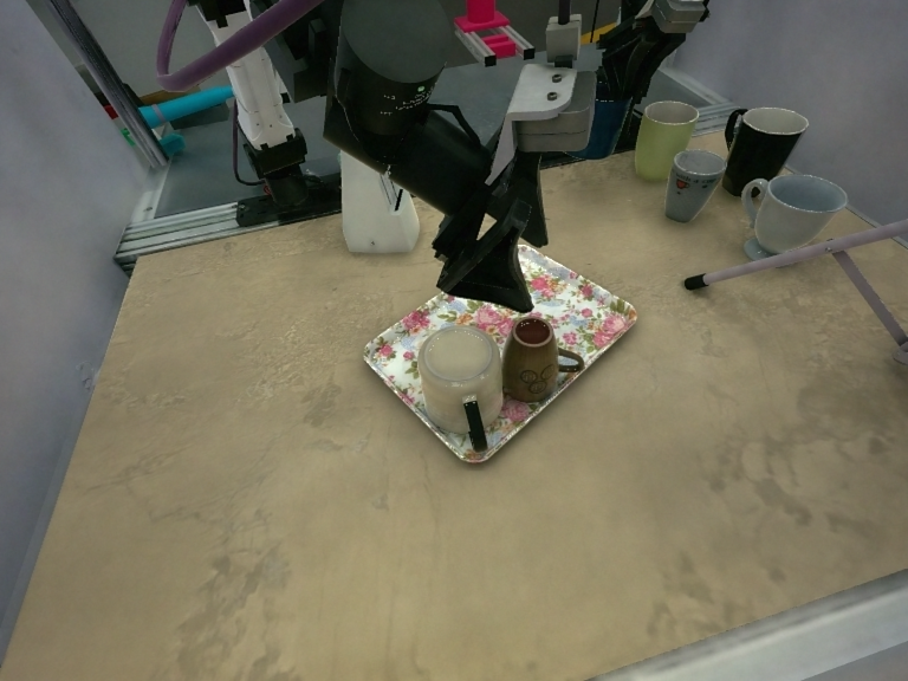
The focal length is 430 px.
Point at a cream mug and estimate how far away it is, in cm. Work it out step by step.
Position in the image: (466, 355)
Endpoints: (459, 325), (459, 433)
Span in the image = 433 - 325 = 108 px
Actual span ≈ 11.6 cm
Depth = focal length · actual span / span in the image = 430 · 11.6 / 108 = 46.2 cm
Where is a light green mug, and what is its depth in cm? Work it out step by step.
Position in the image: (652, 156)
Endpoints: (638, 134), (686, 146)
Span in the image = √((686 - 638)² + (146 - 134)²) = 49 px
Actual span ≈ 7.7 cm
Depth = focal length · actual span / span in the image = 430 · 7.7 / 49 = 67.6 cm
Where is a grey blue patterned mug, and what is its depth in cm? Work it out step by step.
Position in the image: (695, 183)
Endpoints: (669, 174), (711, 195)
Span in the image = √((711 - 669)² + (195 - 174)²) = 47 px
Actual span ≈ 6.7 cm
Depth = focal length · actual span / span in the image = 430 · 6.7 / 47 = 61.3 cm
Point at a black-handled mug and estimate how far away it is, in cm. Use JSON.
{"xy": [758, 136], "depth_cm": 61.4}
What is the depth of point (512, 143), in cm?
25.2
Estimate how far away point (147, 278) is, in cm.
68.4
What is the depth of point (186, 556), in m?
0.41
